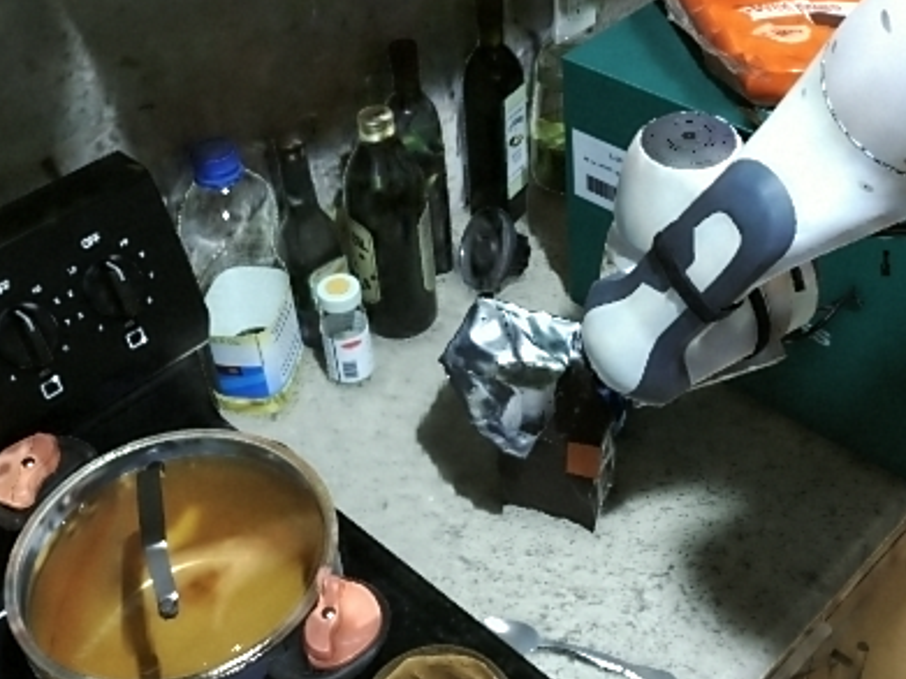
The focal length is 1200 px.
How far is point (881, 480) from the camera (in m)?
1.073
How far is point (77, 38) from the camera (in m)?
0.966
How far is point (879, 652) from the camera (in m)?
1.394
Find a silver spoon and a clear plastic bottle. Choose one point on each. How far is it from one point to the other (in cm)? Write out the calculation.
Silver spoon: pixel (510, 633), depth ≈ 97.5 cm
Clear plastic bottle: pixel (242, 251), depth ≈ 105.6 cm
Gap across the image ≈ 39.4 cm
Depth gap = 105.6 - 97.5 = 8.1 cm
Distance = sqrt(gap across the image^2 + depth gap^2) = sqrt(39.4^2 + 8.1^2) = 40.2 cm
